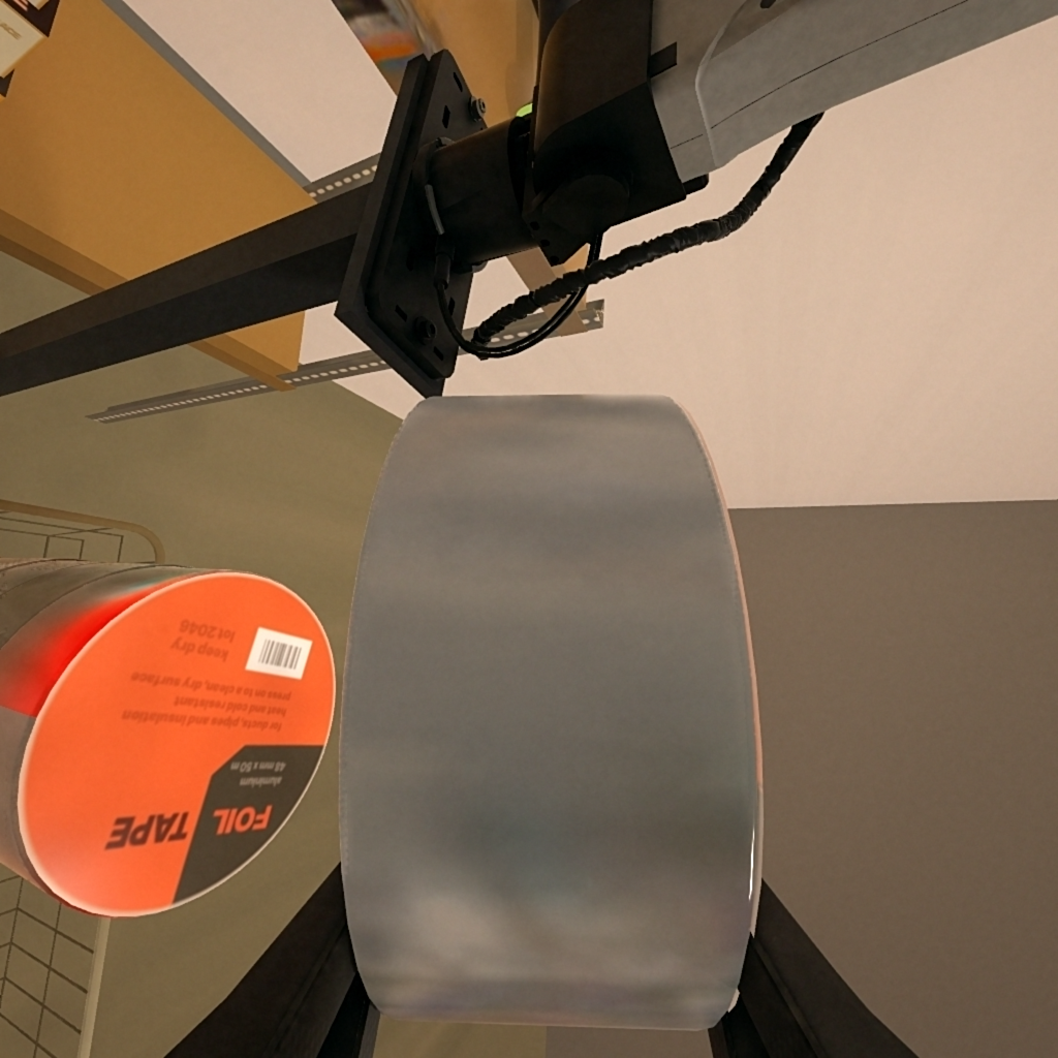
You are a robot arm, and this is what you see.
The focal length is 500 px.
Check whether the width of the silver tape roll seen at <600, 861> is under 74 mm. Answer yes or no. Yes.
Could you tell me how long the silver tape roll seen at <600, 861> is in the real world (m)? 0.095 m.
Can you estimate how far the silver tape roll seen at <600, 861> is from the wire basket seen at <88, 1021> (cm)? 65.6 cm.
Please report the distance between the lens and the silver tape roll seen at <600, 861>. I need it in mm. 60 mm.
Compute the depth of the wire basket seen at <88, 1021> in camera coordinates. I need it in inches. 16.9 in.
